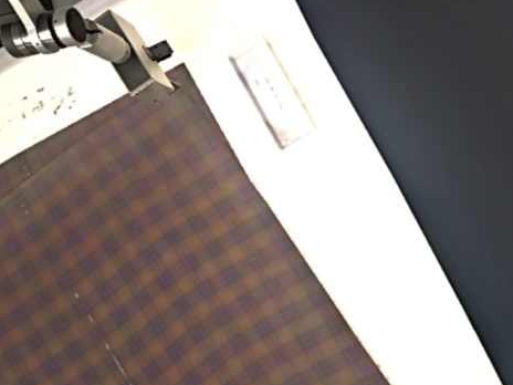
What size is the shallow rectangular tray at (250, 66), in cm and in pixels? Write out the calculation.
Real span ≈ 22.6 cm
Edges: (242, 44), (298, 142)
Apparent span = √((298 - 242)² + (142 - 44)²) = 113 px
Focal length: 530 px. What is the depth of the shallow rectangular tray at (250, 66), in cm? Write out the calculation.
Distance = focal length × real span / apparent span = 530 × 22.6 / 113 = 106.0 cm
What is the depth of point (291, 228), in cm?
101.8
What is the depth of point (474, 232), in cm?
97.0
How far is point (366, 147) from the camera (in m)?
1.019
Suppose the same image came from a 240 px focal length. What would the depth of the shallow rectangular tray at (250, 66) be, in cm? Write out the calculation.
Distance = focal length × real span / apparent span = 240 × 22.6 / 113 = 48.0 cm
